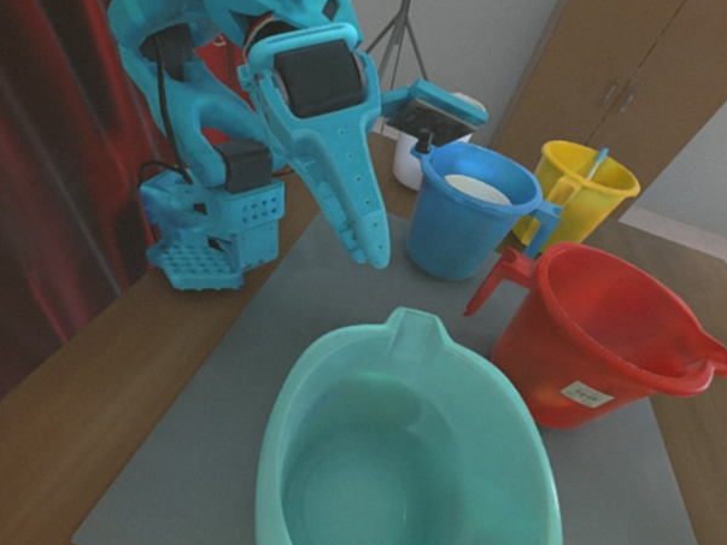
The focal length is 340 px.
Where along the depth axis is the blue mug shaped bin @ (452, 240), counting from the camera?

13.6 inches

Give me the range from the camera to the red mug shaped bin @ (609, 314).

11.7 inches

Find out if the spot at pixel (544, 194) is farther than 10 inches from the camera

yep

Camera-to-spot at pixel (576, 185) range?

15.2 inches

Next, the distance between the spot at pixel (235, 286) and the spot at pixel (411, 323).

7.4 inches

